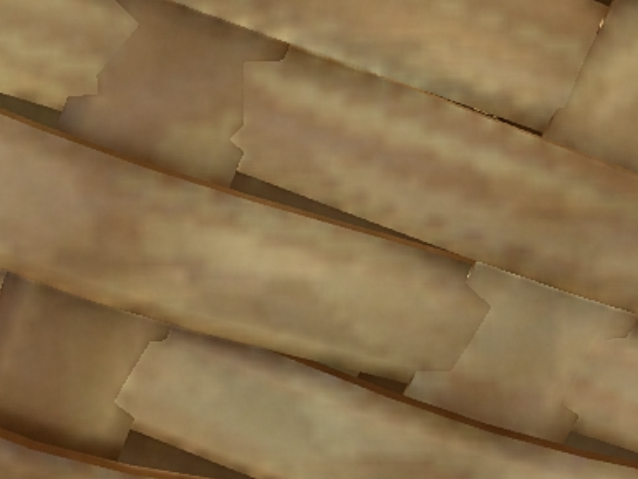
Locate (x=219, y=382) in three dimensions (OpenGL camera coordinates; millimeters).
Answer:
(-3, -4, -37)

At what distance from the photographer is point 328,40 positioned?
0.034m

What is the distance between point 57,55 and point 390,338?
12 millimetres

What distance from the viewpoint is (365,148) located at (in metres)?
0.035

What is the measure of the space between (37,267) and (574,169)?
0.56 inches

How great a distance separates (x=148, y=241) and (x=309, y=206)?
1.2cm

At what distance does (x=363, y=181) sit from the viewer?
3.5 cm

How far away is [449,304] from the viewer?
0.037 metres

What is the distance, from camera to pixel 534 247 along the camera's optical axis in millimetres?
36

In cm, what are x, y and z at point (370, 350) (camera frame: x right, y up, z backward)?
(0.1, -0.3, -3.7)

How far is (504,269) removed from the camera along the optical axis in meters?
0.036

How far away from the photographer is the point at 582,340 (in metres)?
0.038

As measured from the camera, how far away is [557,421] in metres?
0.039

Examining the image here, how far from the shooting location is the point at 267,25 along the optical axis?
0.110ft

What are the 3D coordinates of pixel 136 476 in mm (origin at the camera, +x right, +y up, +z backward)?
(-5, -7, -38)

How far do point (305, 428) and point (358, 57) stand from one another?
1.1cm
